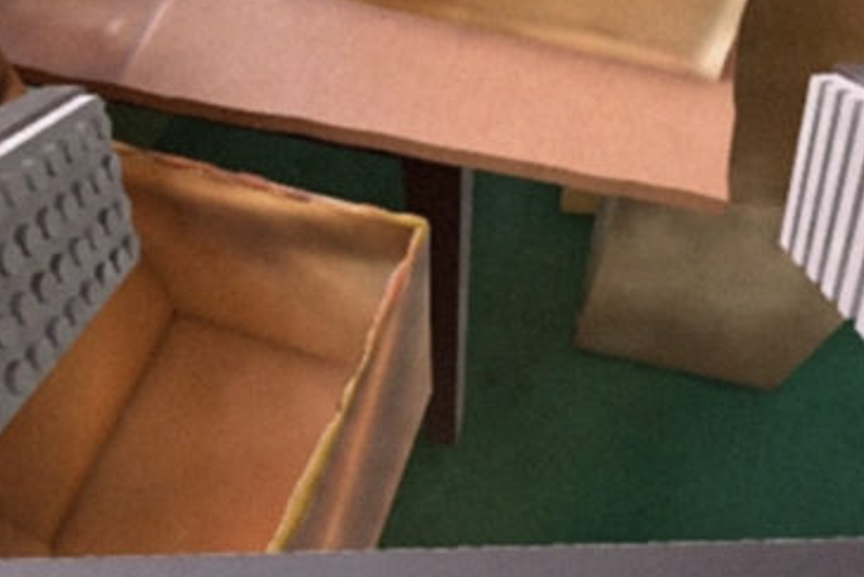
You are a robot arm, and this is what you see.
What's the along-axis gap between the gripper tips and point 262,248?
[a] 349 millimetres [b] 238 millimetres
[a] 349 millimetres
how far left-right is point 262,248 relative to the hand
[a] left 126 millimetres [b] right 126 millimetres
[a] left 126 millimetres
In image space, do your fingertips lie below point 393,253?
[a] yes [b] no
[b] no
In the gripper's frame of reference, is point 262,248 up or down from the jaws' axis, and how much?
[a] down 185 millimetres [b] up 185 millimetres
[a] down 185 millimetres
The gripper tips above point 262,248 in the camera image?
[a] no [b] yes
[b] yes
